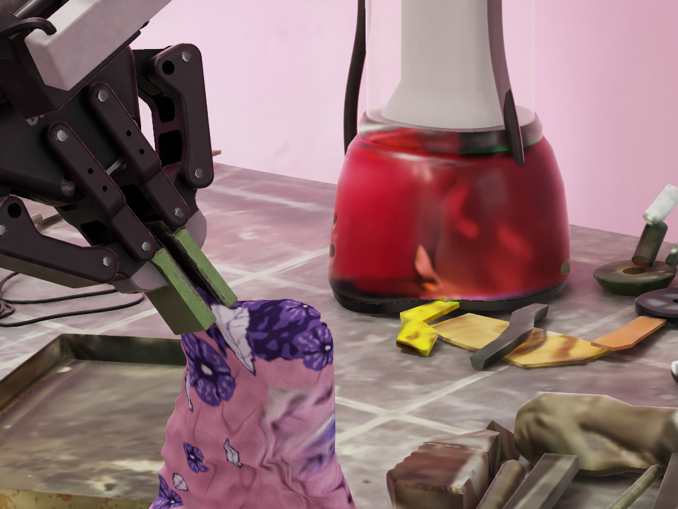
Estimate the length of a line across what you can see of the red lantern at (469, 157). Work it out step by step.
Physical span ≈ 12.6 cm
Opposite edges: (344, 157), (555, 157)
Apparent span = 555 - 344 = 211 px
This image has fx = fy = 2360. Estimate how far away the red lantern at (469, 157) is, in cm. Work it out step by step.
Depth = focal length × physical span / apparent span = 2360 × 12.6 / 211 = 140.9 cm
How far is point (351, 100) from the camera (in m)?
1.487
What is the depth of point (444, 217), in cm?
136.7
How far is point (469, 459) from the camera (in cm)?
110.9
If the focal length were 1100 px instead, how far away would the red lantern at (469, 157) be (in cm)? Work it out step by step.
Depth = focal length × physical span / apparent span = 1100 × 12.6 / 211 = 65.7 cm
